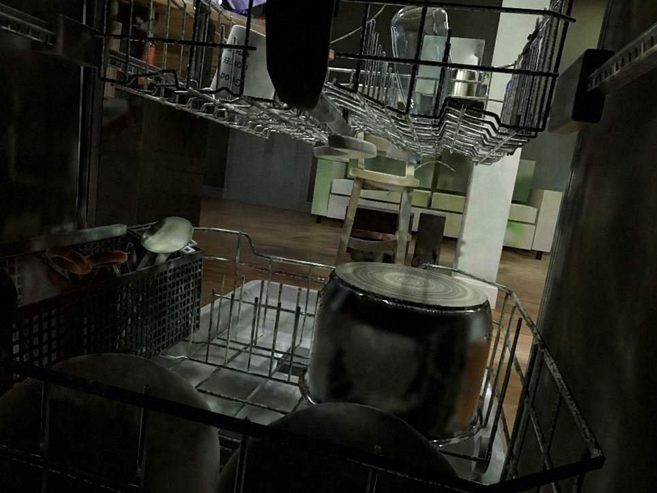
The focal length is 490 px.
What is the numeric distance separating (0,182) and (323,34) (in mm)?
356

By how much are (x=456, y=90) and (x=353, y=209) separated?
2.444 feet

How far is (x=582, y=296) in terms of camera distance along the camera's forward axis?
38.3 cm

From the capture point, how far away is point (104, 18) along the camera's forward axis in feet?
1.798

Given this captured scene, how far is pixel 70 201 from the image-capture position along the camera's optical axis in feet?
1.968

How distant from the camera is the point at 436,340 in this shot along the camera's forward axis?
518mm

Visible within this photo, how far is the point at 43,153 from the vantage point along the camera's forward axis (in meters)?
0.547

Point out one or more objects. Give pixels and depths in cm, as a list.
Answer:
- serving spoon [179,233]: 64.0 cm
- scissors [59,255]: 48.4 cm
- wooden stool [378,183]: 245.9 cm

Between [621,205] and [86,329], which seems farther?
[86,329]

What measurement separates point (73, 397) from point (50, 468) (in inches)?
3.77

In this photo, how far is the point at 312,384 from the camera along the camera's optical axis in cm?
60.2

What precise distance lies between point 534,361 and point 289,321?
709 millimetres

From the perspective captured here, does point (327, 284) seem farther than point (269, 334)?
No

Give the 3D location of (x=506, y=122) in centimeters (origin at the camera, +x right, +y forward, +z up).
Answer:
(28.4, 78.1, 19.7)

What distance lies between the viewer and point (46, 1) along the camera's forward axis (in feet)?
1.701

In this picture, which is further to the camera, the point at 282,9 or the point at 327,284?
the point at 327,284

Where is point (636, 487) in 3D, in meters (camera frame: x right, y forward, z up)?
(0.156, 0.247, -0.122)

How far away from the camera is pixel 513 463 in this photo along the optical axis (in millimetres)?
418
